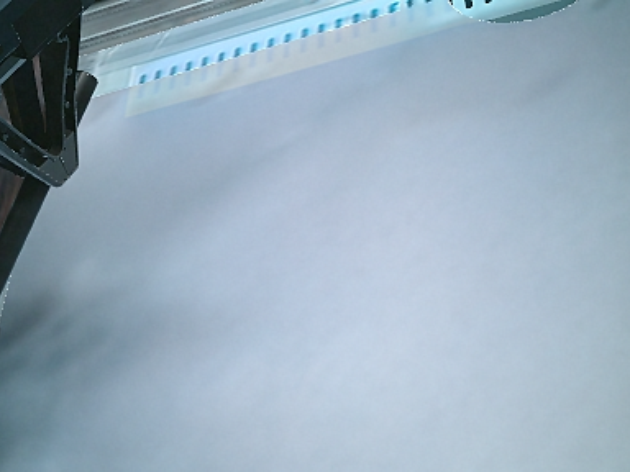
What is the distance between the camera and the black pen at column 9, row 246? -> The depth is 0.373 meters.
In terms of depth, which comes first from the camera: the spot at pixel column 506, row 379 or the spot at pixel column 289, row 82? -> The closer one is the spot at pixel column 506, row 379.
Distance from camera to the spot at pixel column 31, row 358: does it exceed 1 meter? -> no
